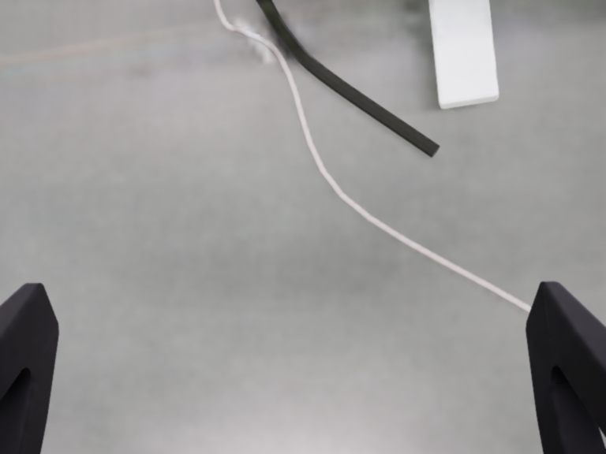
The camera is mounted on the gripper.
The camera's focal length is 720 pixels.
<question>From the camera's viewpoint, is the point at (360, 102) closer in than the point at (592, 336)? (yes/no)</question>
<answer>No.</answer>
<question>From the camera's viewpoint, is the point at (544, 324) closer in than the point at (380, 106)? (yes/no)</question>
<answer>Yes.</answer>
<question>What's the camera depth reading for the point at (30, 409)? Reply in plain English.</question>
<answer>About 12.4 cm from the camera.</answer>
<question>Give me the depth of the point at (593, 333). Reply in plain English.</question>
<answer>It's about 11.2 cm away.</answer>
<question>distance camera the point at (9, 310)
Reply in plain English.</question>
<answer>11.9 cm from the camera.</answer>
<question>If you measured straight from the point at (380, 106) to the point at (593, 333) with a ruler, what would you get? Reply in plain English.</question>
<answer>That's roughly 73.0 cm.</answer>
